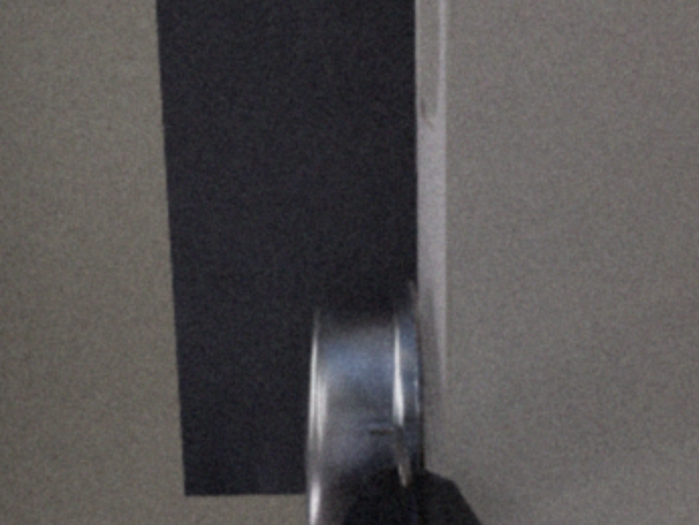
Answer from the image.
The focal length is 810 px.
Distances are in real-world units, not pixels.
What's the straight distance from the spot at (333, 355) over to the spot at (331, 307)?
about 21 millimetres
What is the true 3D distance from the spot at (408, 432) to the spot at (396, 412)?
about 7 millimetres
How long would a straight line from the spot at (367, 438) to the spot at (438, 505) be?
about 35 millimetres
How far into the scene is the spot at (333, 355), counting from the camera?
about 229 millimetres
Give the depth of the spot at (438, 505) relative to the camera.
about 189 millimetres
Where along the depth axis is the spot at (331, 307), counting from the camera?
about 246 millimetres
